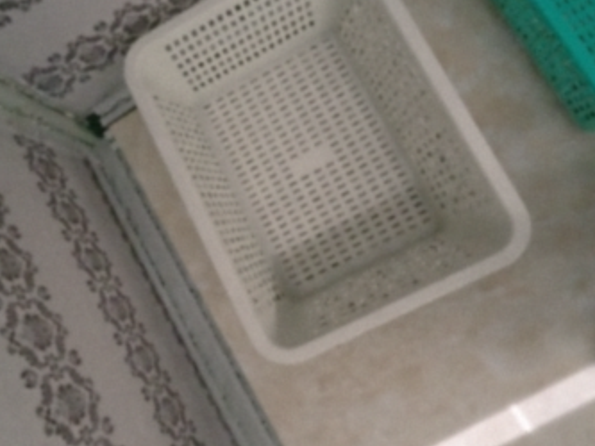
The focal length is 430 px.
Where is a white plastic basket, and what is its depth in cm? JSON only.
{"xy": [284, 323], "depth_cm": 42.9}
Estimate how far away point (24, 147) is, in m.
0.463
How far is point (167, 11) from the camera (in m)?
0.482
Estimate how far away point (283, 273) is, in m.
0.494
